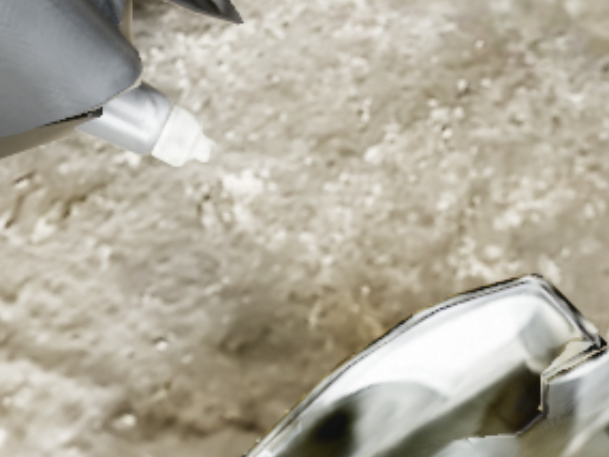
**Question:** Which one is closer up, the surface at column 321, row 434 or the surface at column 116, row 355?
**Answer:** surface at column 321, row 434

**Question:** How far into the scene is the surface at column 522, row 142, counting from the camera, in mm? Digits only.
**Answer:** 655

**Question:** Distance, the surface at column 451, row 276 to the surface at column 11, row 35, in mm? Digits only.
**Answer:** 226

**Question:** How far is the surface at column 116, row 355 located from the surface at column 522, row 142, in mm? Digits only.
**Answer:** 212

